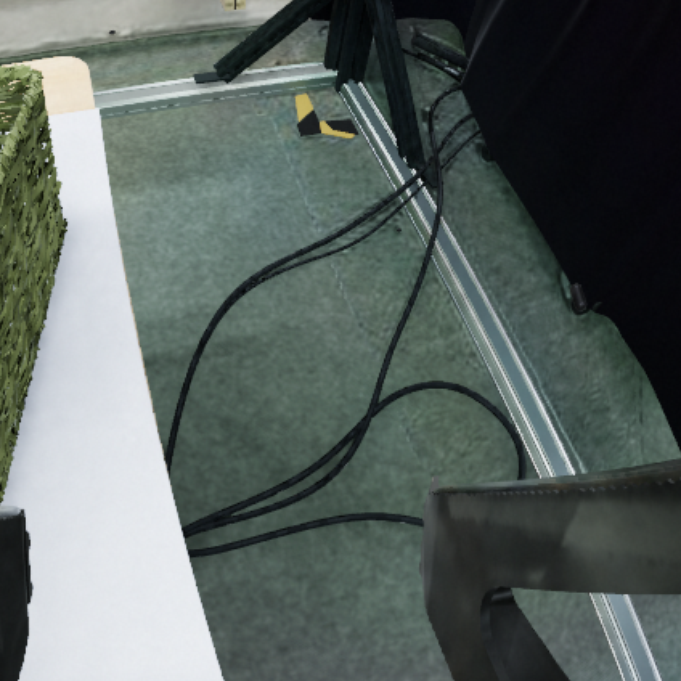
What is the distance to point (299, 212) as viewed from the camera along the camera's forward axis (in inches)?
48.93

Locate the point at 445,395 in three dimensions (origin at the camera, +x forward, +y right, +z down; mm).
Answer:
(1114, 177, 97)

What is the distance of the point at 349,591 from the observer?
0.93 m

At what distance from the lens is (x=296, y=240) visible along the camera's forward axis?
3.973 feet

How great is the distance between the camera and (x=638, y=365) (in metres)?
1.21

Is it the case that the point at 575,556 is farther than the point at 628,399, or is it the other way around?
the point at 628,399

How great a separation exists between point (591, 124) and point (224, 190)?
0.70 meters

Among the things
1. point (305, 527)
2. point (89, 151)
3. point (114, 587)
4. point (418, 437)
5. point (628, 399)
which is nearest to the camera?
point (114, 587)

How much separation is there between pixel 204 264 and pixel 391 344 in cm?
35.6

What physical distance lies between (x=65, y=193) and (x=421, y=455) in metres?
0.78

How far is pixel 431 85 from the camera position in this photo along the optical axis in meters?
1.50

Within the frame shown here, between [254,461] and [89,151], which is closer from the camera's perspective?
[89,151]

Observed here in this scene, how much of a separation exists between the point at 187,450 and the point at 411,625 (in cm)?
42.9

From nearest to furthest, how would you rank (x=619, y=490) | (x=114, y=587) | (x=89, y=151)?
(x=619, y=490) < (x=114, y=587) < (x=89, y=151)

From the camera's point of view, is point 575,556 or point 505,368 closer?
point 575,556

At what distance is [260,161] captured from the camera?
4.228ft

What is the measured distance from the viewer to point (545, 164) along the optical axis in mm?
1204

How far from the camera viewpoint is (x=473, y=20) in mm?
1475

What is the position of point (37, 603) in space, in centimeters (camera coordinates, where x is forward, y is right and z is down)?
(27.5, -13.1, 13.1)

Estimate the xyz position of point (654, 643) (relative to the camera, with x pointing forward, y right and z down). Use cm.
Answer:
(96.0, 52.9, 52.2)

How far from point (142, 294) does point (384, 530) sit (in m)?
0.56

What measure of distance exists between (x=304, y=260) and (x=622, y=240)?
56.1 cm

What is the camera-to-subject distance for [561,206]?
117.9 cm
